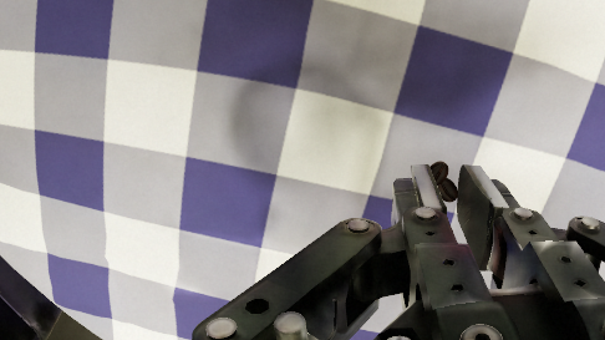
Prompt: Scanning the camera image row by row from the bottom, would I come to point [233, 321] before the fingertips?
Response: Yes.

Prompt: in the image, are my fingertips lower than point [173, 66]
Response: Yes.

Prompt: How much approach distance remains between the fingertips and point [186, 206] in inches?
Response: 1.9in.

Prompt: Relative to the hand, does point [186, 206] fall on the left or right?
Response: Left.

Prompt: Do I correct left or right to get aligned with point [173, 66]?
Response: Left.

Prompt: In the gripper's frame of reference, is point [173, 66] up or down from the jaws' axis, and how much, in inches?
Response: 1.5in up.

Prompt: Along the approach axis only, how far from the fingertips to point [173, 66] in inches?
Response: 1.8in.

